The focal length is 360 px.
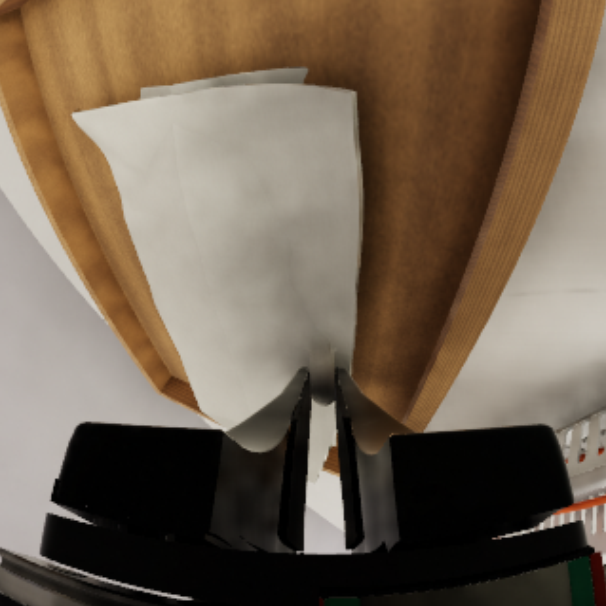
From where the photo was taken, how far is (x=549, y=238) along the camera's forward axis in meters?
0.08

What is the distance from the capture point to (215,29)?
0.07 meters

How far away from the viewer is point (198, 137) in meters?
0.09

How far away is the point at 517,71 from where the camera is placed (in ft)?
0.17

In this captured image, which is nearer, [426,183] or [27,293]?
[426,183]

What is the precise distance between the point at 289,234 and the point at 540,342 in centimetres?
9.1

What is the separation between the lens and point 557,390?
0.364ft

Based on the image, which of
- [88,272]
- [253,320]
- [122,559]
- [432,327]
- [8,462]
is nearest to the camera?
[122,559]

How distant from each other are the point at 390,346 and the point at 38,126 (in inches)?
7.04

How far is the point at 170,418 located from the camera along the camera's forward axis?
1.068 feet

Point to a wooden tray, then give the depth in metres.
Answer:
(502, 234), 0.062 metres

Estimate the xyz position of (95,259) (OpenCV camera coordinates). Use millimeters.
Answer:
(-114, -27, 173)

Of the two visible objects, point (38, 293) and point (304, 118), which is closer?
point (304, 118)

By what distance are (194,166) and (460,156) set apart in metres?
0.07

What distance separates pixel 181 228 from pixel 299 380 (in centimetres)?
6.7

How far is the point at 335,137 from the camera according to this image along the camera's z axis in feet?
0.24

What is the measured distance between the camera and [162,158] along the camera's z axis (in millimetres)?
98

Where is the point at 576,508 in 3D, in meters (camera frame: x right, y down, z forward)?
(0.162, 0.117, 0.139)

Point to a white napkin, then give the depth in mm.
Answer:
[255,198], 99 mm
